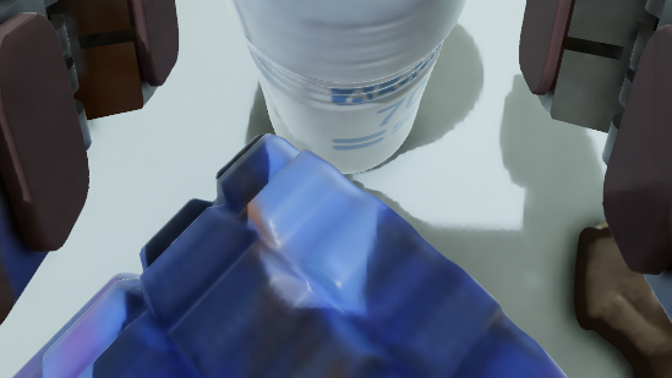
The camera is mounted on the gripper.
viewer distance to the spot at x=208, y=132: 0.264 m
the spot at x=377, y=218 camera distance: 0.123 m
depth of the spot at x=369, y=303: 0.121 m
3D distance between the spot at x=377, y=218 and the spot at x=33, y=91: 0.074 m
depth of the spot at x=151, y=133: 0.264 m
